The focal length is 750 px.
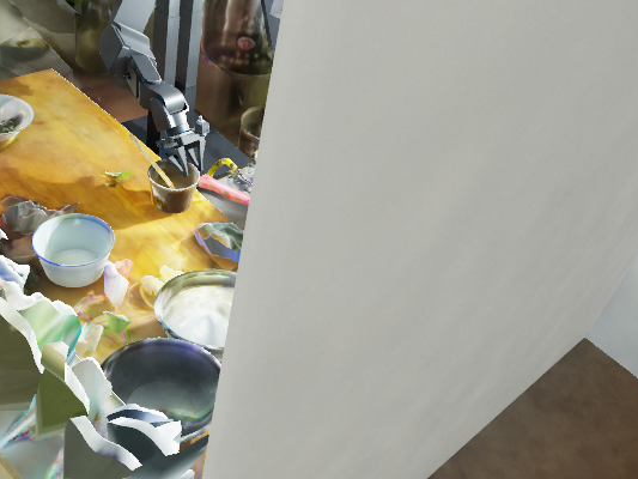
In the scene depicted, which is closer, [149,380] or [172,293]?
[149,380]

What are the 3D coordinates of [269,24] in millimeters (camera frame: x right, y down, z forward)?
(-155, -681, 2386)

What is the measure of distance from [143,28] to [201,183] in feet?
1.504

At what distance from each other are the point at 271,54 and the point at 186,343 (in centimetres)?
216.6

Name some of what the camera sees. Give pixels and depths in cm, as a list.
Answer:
- white round container [78,255]: 168.9 cm
- pinkish-red utensil [239,196]: 202.3 cm

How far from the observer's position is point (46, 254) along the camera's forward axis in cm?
164.7

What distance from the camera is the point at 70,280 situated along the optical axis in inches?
62.75

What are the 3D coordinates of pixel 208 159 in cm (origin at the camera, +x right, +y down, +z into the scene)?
(-43.2, -31.3, 296.7)

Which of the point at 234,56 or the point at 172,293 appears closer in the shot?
the point at 172,293

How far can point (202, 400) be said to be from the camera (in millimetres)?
1453

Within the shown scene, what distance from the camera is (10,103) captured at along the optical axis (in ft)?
6.509

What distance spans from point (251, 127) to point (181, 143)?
1.516m

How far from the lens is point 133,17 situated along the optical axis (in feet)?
6.686

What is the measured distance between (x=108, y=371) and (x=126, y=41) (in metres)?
0.906

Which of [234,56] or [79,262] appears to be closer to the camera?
[79,262]

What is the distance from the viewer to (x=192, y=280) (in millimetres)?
1628

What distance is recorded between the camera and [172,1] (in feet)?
7.872

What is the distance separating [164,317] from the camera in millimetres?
1545
